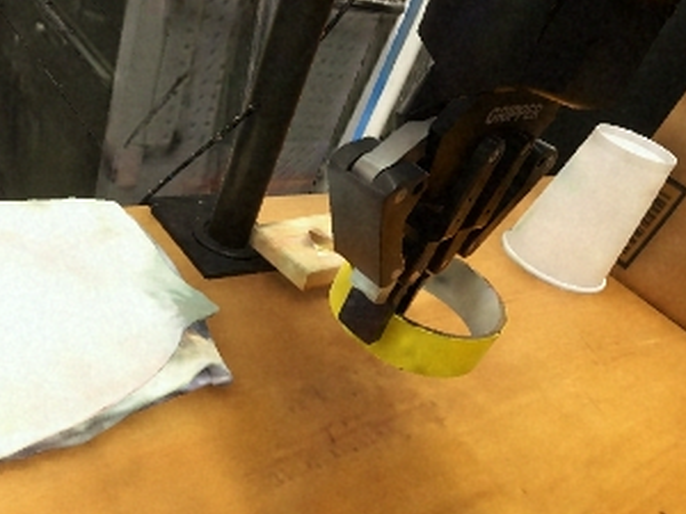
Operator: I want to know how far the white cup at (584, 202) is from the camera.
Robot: 53.7 cm.
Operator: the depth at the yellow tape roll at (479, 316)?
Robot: 36.0 cm or so.
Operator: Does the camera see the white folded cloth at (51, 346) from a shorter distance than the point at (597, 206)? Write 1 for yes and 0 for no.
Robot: 1
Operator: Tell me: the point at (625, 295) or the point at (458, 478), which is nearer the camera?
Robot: the point at (458, 478)
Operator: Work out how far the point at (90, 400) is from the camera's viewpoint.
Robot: Depth: 26.2 cm.
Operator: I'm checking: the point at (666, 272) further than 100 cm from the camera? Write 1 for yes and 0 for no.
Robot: 0
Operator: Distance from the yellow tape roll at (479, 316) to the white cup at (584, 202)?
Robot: About 21.6 cm, straight-line.
